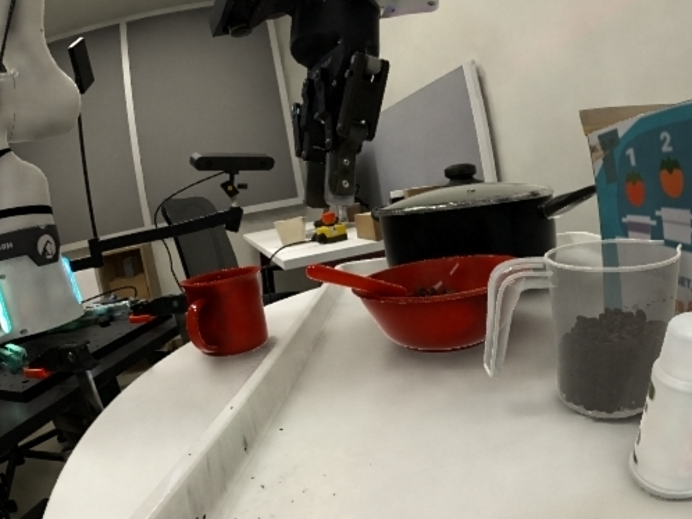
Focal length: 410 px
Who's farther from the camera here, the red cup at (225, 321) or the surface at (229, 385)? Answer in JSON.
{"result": "red cup at (225, 321)"}

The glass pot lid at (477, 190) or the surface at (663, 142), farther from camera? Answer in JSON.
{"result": "glass pot lid at (477, 190)"}

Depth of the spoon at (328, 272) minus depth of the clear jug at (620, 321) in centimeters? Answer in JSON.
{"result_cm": 13.4}

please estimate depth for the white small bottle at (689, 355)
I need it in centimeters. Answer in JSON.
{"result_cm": 11.2}

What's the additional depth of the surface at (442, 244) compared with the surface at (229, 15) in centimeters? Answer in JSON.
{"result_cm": 16.7}

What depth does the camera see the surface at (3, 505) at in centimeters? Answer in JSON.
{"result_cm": 28.6}

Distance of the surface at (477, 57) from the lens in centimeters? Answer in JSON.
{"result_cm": 129.6}

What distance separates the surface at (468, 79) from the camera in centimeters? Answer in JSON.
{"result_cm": 128.0}

